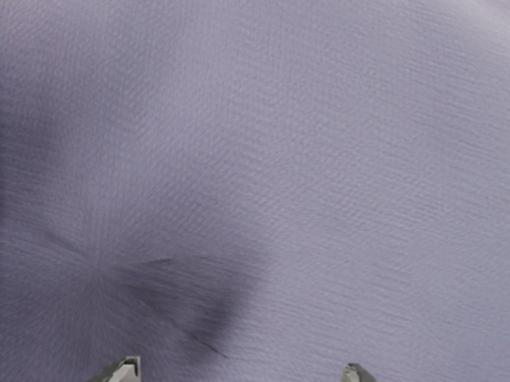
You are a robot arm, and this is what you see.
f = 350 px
Question: vertical distance from gripper axis to point (198, 31) (tool frame)?
Answer: Up by 3.7 inches

Question: What's the distance from the claw tips to point (207, 14)?
Answer: Approximately 5.9 inches

Question: Would the gripper still be short of point (289, 337) after advancing 4 inches in the direction it points? Reply YES or NO.
Answer: NO

Question: gripper has to go left to reach point (289, 337)? Reply YES or NO.
Answer: NO

Question: Compute the lateral displacement of point (198, 31) from the center of the fingertips.
Answer: Left by 0.9 inches

Question: How much reach is still needed along the approach axis to get level with point (198, 31)?
Answer: Approximately 4.1 inches

